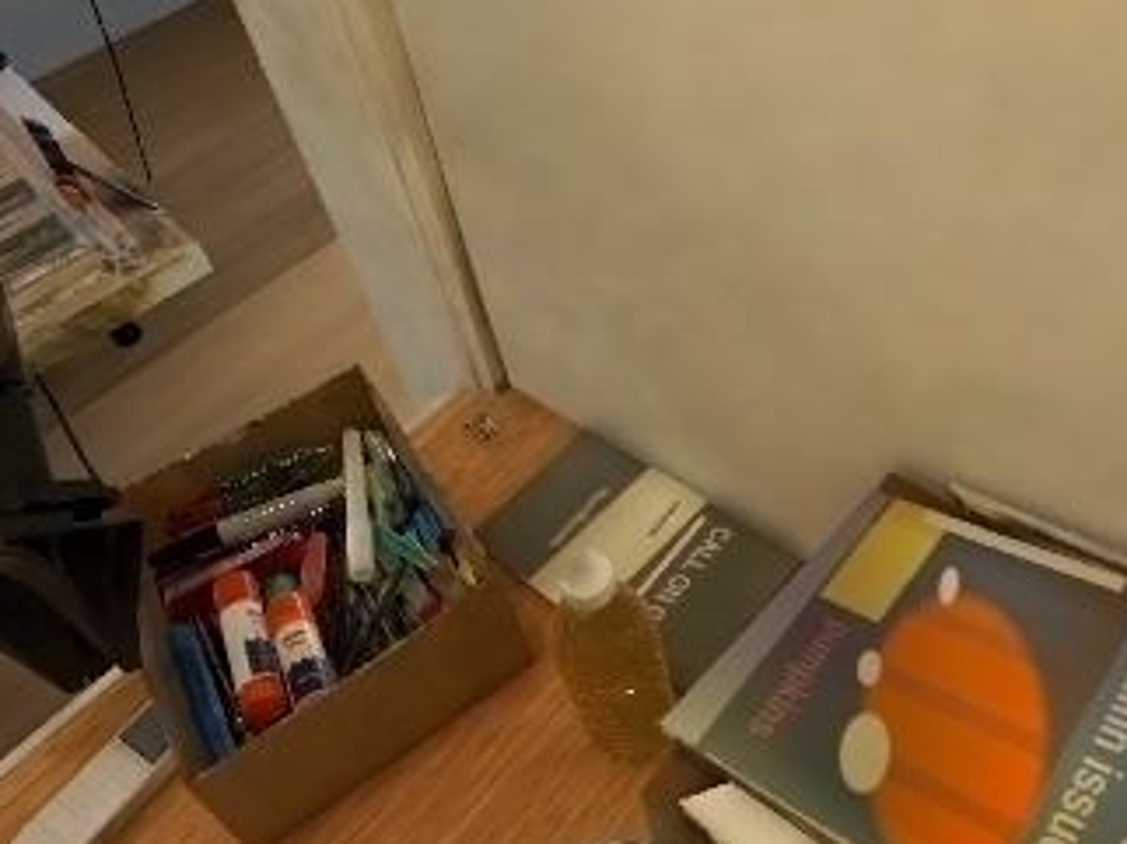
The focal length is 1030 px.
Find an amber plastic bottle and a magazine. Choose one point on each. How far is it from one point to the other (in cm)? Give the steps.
Amber plastic bottle: at (610, 716), depth: about 58.0 cm
Magazine: at (1065, 737), depth: about 43.3 cm
Offset in the image plane: about 20.8 cm
Depth offset = 58.0 - 43.3 = 14.7 cm
Total distance = sqrt(offset in the image plane^2 + depth offset^2) = sqrt(20.8^2 + 14.7^2) = 25.5 cm
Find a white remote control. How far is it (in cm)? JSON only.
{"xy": [57, 838], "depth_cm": 62.1}
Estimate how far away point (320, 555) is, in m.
0.700
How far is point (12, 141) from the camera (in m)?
1.181
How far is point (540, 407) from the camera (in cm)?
84.9
